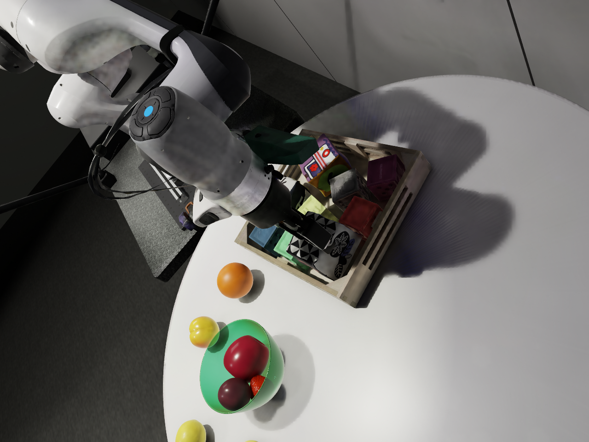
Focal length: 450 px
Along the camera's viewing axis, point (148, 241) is 136 centimeters out.
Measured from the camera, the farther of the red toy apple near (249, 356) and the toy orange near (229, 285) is the toy orange.
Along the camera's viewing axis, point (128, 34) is 64 centimeters out.
